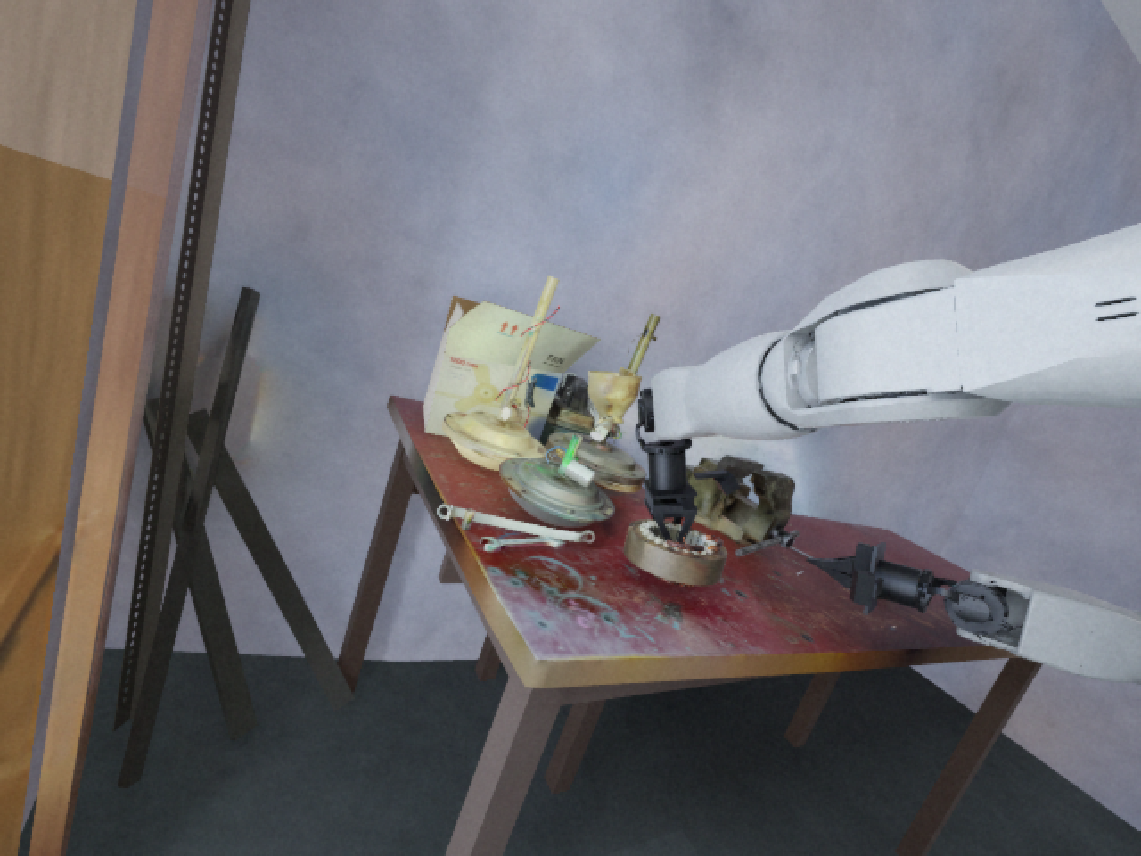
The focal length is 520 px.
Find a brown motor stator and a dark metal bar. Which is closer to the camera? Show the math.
Brown motor stator: at (669, 562), depth ≈ 68.6 cm
Dark metal bar: at (188, 528), depth ≈ 104.3 cm
Compare the depths: 68.6 < 104.3
Answer: brown motor stator
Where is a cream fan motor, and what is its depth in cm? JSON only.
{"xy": [505, 428], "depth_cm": 98.6}
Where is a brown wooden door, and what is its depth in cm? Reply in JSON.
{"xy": [86, 582], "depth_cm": 58.5}
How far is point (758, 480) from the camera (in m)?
1.01
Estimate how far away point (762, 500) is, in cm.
101.6
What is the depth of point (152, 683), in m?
1.01
